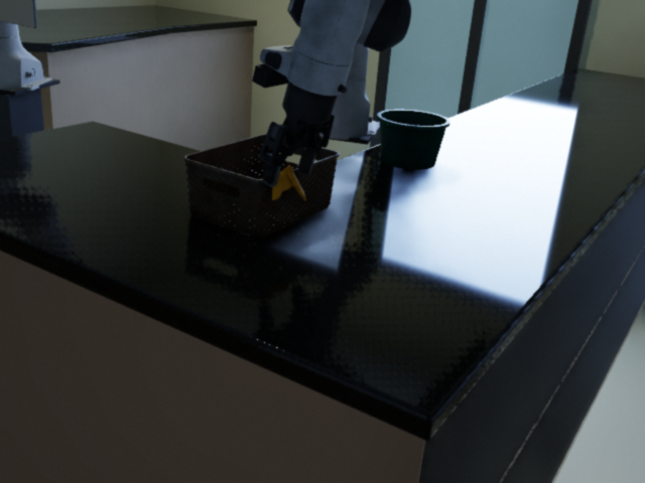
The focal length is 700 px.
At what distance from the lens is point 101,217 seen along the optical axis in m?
1.178

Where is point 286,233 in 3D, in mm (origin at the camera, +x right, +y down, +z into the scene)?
(-60, -13, 1171)

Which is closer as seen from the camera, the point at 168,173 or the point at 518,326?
the point at 518,326

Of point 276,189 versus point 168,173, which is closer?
point 276,189

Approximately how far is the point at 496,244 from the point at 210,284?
19.94 inches

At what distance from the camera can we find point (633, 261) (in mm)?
2141

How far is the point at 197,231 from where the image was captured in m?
1.152

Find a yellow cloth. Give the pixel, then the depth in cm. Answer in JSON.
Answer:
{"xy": [286, 179], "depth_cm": 111.9}

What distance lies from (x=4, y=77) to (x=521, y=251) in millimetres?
1476

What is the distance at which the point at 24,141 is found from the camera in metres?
1.553

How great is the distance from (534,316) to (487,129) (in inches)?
39.62

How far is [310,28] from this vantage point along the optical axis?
0.956 m

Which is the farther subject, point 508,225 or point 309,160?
point 508,225

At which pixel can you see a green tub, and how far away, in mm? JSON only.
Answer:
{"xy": [404, 140], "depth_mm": 1530}

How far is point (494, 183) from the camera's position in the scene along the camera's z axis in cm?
151.3

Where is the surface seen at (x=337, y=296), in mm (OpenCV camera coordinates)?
(20, 77, 977)

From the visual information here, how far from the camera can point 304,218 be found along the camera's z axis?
1241 millimetres

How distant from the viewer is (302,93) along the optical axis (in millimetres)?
1002

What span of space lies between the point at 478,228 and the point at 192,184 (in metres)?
0.510
